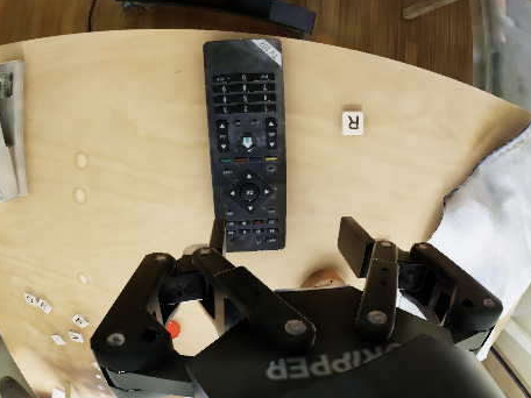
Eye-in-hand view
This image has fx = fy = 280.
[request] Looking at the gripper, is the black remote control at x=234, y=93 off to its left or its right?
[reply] left
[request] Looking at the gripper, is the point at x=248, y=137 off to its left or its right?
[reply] left
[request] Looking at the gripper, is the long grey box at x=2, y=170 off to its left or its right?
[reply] left
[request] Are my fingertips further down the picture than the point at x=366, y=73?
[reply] yes
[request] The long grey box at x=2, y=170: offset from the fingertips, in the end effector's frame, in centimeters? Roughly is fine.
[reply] left: 24, up: 3, forward: 4
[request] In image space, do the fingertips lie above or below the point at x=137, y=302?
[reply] above
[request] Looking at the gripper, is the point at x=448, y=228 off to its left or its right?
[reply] right
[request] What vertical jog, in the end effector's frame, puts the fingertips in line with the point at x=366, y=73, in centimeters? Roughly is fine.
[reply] up: 10
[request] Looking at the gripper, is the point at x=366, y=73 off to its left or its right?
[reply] right
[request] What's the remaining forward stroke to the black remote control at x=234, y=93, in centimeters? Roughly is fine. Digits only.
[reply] 4
